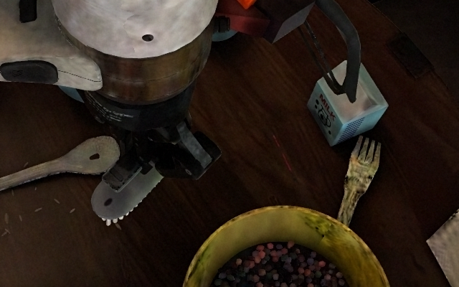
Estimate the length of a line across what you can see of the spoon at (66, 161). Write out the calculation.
True span ≈ 9.2 cm
Edge pixels: (20, 171), (119, 151)
Span in pixels = √((119 − 20)² + (171 − 151)²) = 101 px
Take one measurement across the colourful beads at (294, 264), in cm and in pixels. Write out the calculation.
True span ≈ 6.2 cm
Edge pixels: (264, 264), (336, 264)
Span in pixels = 336 − 264 = 72 px
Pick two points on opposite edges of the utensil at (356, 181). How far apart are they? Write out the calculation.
True span ≈ 2.3 cm
Edge pixels: (345, 178), (368, 186)
Span in pixels = √((368 − 345)² + (186 − 178)²) = 24 px
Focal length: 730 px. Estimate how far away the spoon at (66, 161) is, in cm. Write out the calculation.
Depth = focal length × true span ÷ span in pixels = 730 × 9.2 ÷ 101 = 66.5 cm
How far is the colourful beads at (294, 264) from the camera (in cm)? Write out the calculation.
Depth = focal length × true span ÷ span in pixels = 730 × 6.2 ÷ 72 = 62.9 cm
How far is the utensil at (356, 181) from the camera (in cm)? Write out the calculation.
Depth = focal length × true span ÷ span in pixels = 730 × 2.3 ÷ 24 = 70.0 cm
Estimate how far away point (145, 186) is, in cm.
60.0
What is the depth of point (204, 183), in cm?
68.6
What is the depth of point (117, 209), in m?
0.590
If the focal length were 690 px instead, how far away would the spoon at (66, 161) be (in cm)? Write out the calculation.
Depth = focal length × true span ÷ span in pixels = 690 × 9.2 ÷ 101 = 62.9 cm
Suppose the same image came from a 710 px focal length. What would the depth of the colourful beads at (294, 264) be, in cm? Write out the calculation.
Depth = focal length × true span ÷ span in pixels = 710 × 6.2 ÷ 72 = 61.1 cm
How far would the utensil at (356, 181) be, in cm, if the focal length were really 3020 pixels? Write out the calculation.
Depth = focal length × true span ÷ span in pixels = 3020 × 2.3 ÷ 24 = 289.4 cm
